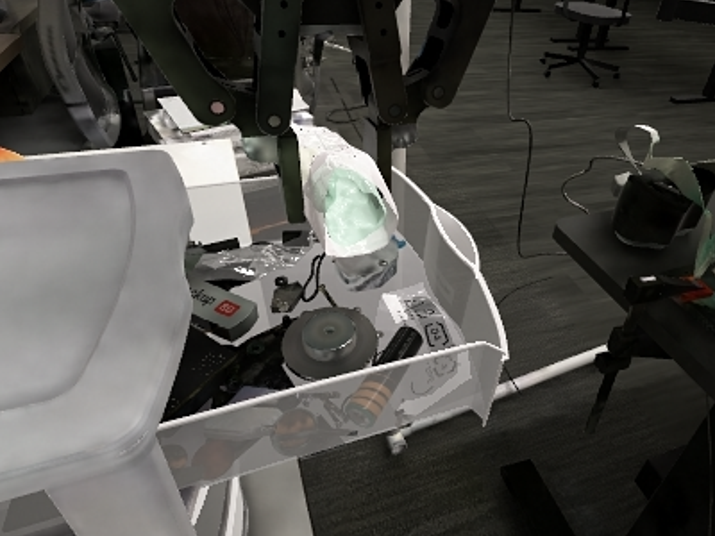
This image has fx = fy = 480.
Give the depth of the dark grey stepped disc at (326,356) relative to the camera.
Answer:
about 0.226 m
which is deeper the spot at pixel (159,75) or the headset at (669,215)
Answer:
the spot at pixel (159,75)
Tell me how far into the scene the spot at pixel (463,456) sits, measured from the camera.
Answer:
about 1.163 m
